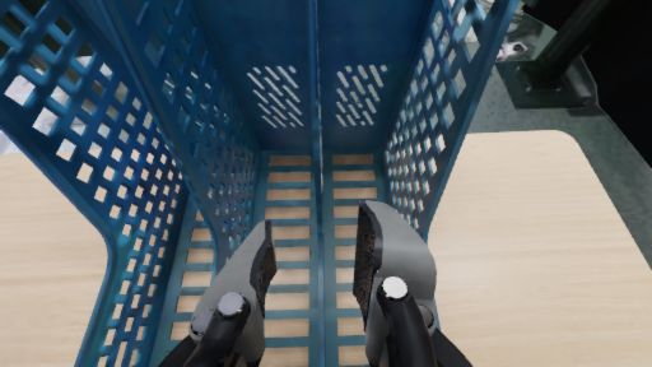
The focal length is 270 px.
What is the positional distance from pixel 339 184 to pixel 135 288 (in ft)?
0.75

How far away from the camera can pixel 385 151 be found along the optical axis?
0.34 meters

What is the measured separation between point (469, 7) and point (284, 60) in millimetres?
143

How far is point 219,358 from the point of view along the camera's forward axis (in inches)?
2.60

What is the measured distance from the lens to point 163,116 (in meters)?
0.14

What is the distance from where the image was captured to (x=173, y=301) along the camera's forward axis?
274 mm

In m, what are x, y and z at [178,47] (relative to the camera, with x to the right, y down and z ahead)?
(-0.088, -0.081, 0.159)

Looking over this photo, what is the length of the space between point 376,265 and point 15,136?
0.657 feet

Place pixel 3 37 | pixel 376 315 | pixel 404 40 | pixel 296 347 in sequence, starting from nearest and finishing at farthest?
pixel 376 315 < pixel 3 37 < pixel 404 40 < pixel 296 347

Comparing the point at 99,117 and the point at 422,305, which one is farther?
the point at 99,117

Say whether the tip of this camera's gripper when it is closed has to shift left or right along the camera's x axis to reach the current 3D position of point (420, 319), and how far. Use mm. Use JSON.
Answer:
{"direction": "right", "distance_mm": 30}

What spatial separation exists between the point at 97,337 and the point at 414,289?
0.23 metres

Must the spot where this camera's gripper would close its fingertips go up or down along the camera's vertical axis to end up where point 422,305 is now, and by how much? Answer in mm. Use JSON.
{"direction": "down", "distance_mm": 20}

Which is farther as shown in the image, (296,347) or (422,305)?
(296,347)

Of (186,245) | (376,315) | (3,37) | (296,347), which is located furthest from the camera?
(186,245)

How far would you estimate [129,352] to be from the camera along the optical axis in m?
0.22

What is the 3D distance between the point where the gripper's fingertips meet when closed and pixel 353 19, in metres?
0.16

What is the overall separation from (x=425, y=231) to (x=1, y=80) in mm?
272

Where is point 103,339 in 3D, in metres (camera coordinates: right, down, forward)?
(-0.166, 0.117, 0.199)

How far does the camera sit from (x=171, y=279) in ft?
0.93

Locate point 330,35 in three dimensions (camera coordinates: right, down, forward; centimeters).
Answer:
(0.3, -11.6, 20.9)

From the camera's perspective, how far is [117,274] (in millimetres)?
214

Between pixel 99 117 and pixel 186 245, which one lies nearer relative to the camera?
pixel 99 117

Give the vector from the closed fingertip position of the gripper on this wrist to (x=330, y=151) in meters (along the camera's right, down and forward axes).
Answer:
(0.011, -0.063, 0.224)

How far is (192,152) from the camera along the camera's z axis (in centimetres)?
34.0

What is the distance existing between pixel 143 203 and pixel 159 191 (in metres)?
0.03

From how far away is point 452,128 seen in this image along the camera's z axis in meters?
0.16
